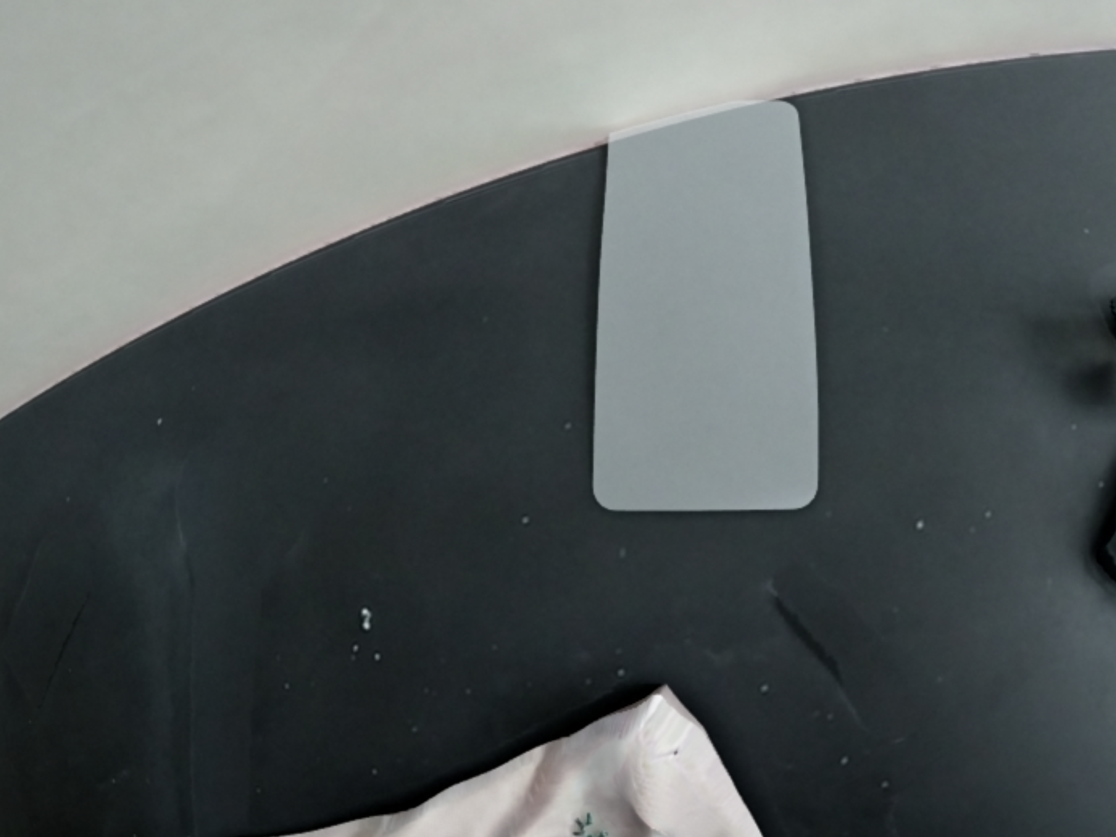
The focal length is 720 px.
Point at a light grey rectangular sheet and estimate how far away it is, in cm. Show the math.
Pixel: (673, 442)
Edges: (598, 305), (812, 305)
Span in pixels = 812 - 598 = 214 px
True span: about 7.3 cm
Distance = focal length * true span / span in pixels = 720 * 7.3 / 214 = 24.6 cm
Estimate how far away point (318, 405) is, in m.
0.249
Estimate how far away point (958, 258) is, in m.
0.235
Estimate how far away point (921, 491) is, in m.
0.220
